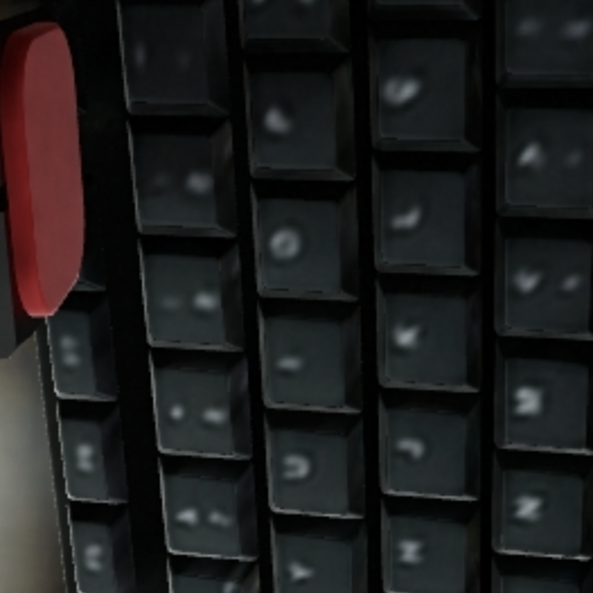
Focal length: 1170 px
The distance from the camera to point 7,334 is 14.0 cm.
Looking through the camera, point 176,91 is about 17.9 cm away.
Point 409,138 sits 17.2 cm from the camera.
